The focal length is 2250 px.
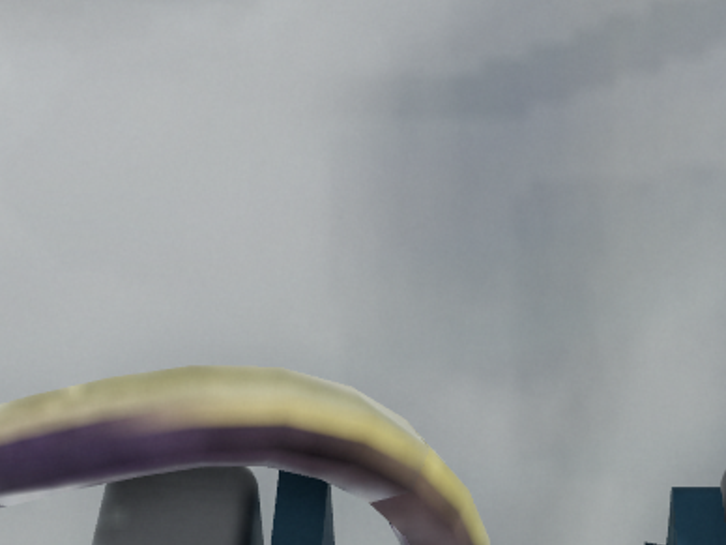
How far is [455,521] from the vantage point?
83 mm

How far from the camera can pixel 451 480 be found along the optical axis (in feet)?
0.27

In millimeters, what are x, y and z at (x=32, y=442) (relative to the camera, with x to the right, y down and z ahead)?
(-11, 6, 77)

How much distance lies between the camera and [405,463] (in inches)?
3.14

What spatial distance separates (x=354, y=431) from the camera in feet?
0.26

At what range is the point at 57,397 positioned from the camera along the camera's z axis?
78mm

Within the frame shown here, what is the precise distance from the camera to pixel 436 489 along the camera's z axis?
82 mm

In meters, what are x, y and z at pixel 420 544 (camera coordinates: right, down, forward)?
(0.002, 0.010, 0.084)

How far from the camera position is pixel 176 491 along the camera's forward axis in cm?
9.0

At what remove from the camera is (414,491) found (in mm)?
80

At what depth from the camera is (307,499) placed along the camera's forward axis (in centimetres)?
8.9

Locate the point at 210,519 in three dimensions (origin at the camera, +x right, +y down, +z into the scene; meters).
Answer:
(-0.006, 0.010, 0.089)

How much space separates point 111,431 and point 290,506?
0.01 meters
